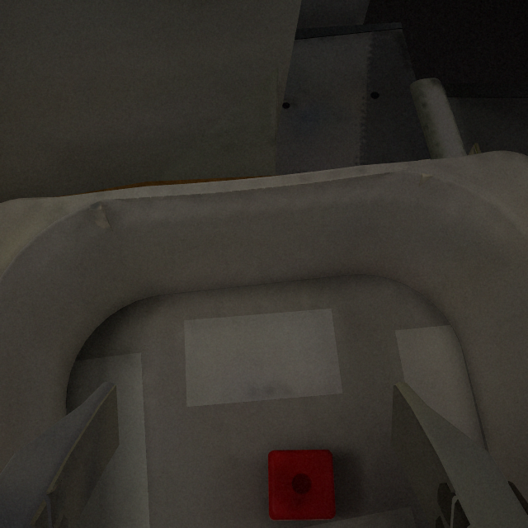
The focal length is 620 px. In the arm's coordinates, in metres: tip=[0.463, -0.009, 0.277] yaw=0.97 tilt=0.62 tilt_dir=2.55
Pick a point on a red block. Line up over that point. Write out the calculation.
Red block: pixel (310, 498)
Spot straight below the gripper: (261, 473)
Gap right in the image ≈ 0.025 m
Gap up in the image ≈ -0.015 m
Image right, in the arm's axes = (cos(yaw), sin(yaw)) = (cos(0.97), sin(0.97)) = (0.565, 0.825)
Image up, in the arm's axes = (-sin(yaw), cos(yaw)) = (-0.825, 0.565)
Move = gap right × image right + gap up × image up = 0.025 × (0.565, 0.825) + (-0.015) × (-0.825, 0.565) = (0.026, 0.012) m
New position = tip + move = (0.463, -0.009) + (0.026, 0.012) = (0.489, 0.003) m
Length of the move = √(0.026² + 0.012²) = 0.029 m
Lined up already (within 0.02 m)? 0.029 ≥ 0.02, so no
